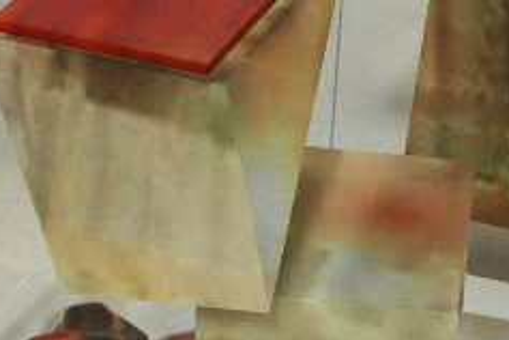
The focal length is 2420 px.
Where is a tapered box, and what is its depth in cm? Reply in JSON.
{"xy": [136, 91], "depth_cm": 84.3}
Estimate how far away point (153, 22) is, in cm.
86.4
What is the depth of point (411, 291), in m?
0.89
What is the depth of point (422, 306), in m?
0.88
